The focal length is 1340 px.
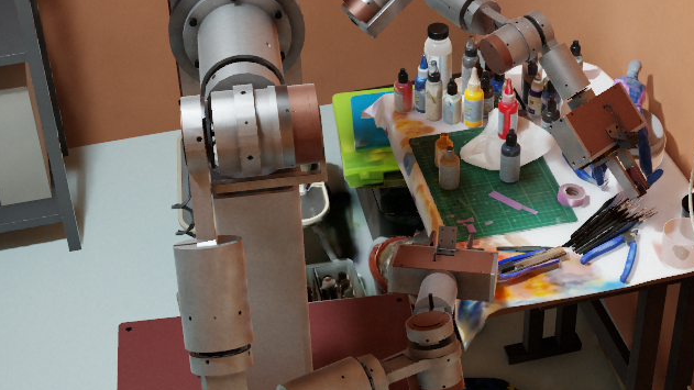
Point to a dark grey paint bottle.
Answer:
[513,176]

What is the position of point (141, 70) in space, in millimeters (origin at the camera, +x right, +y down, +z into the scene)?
(-543, -328, 3543)

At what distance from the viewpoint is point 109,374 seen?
9.736ft

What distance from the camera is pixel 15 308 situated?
3.146 metres

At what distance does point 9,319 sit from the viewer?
3118 mm

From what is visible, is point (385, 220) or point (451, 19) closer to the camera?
point (451, 19)

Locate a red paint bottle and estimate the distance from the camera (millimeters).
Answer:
[399,106], 2478 millimeters

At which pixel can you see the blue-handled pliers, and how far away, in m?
[606,247], 2.153 m

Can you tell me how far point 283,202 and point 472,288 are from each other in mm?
333

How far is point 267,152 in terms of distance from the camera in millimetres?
1527

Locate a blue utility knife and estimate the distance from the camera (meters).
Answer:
(516, 269), 2.114 meters

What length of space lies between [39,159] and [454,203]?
131.9 centimetres

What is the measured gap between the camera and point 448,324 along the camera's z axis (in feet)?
5.772

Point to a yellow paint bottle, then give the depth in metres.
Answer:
[470,121], 2.434 metres

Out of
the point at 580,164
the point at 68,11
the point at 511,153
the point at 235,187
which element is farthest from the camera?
the point at 68,11

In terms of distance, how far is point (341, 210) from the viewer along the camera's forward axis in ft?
11.106

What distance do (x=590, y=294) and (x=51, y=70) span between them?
5.945 feet

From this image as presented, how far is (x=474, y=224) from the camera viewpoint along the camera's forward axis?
87.60 inches

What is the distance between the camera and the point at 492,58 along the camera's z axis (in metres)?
2.130

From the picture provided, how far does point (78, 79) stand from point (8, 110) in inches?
16.77

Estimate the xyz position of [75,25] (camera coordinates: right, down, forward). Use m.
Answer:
(-0.691, -0.431, 3.416)

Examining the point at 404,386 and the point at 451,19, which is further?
the point at 404,386
